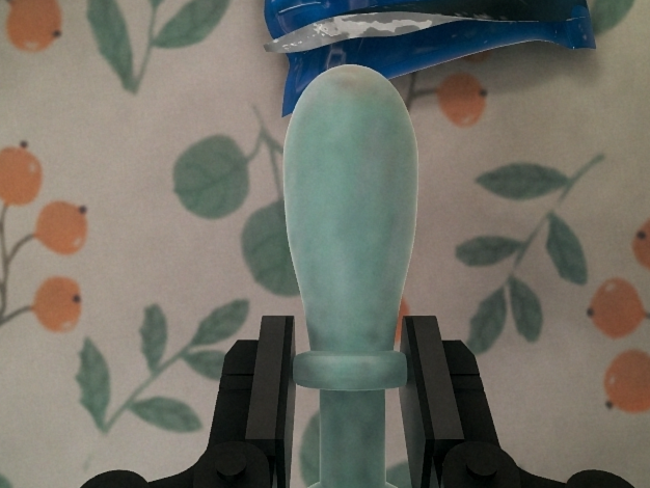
The real-world distance between the spot at (9, 408) and the toy hammer @ (349, 120) is approximately 7.8 inches.
The camera sees the toy hammer @ (349, 120) at a depth of 5.8 inches.
The spot at (106, 81) is at a depth of 11.1 inches.
